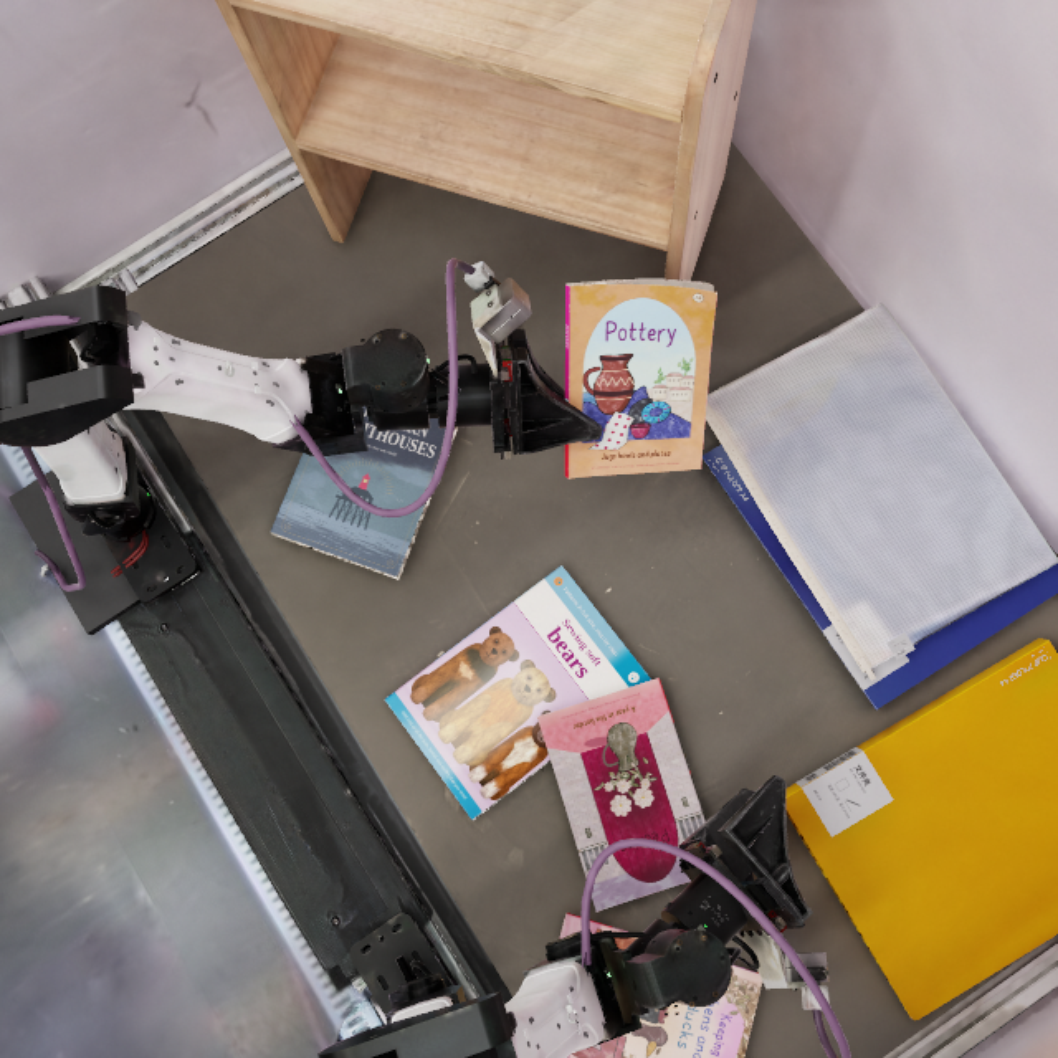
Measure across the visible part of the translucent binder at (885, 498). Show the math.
Actual size ≈ 32.9 cm
Edge pixels: (791, 350), (961, 618)
Size in pixels = √((961 − 791)² + (618 − 350)²) = 317 px
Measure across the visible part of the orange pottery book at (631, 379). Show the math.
Actual size ≈ 13.3 cm
Edge pixels: (565, 379), (709, 379)
Size in pixels = 709 − 565 = 144 px
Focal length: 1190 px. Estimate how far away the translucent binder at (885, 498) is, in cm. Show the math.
Depth = focal length × actual size / size in pixels = 1190 × 32.9 / 317 = 123.5 cm
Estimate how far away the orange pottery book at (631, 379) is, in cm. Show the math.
Depth = focal length × actual size / size in pixels = 1190 × 13.3 / 144 = 109.9 cm
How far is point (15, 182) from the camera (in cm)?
122.7
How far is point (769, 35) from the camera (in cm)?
115.9
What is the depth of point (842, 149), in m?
1.167
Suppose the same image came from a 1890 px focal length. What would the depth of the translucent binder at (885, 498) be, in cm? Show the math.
Depth = focal length × actual size / size in pixels = 1890 × 32.9 / 317 = 196.2 cm
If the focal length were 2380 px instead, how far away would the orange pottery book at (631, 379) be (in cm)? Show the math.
Depth = focal length × actual size / size in pixels = 2380 × 13.3 / 144 = 219.8 cm
